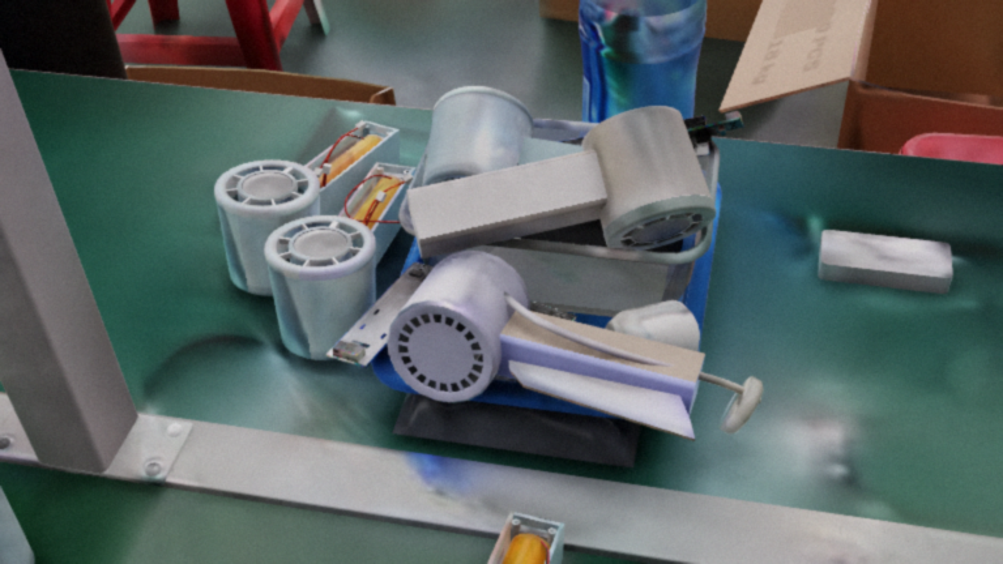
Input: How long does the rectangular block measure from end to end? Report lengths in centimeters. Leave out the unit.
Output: 7.3
